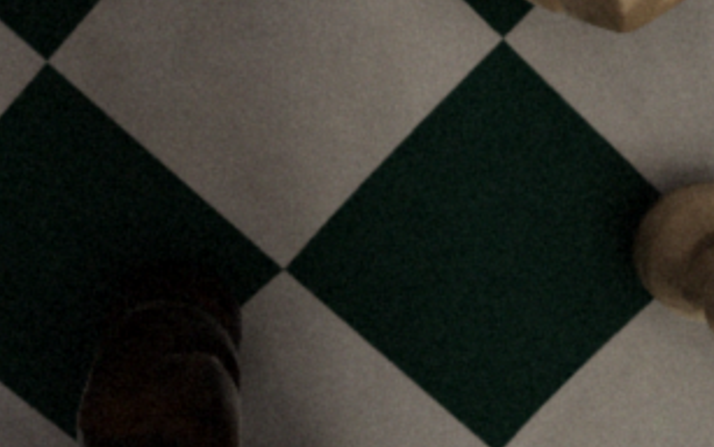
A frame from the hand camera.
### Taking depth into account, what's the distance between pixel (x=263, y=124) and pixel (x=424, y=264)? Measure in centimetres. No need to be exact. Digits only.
3

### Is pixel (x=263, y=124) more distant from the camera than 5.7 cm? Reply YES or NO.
YES

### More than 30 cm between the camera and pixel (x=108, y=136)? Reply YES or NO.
NO

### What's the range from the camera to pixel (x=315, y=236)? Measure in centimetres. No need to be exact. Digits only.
14

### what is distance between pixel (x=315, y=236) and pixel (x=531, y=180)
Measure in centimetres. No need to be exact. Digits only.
3

